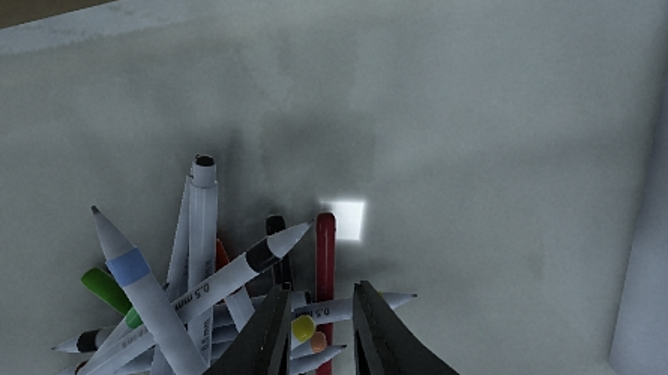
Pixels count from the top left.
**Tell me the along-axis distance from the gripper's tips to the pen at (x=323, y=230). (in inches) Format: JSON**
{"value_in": 1.6}

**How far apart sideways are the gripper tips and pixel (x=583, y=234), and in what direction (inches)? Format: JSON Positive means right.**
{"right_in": 5.3}

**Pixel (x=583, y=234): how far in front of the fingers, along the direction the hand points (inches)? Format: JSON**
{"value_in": 2.0}

